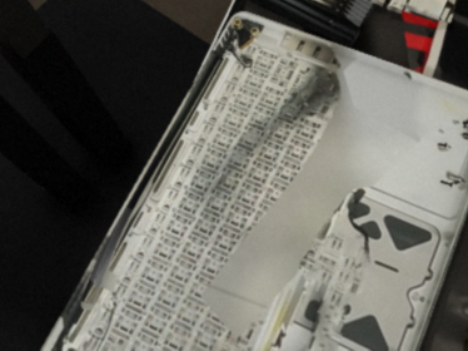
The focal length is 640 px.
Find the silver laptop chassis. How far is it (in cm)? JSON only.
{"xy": [308, 191], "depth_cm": 48.8}
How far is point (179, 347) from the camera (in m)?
0.446
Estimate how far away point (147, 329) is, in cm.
45.3
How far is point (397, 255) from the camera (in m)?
0.463
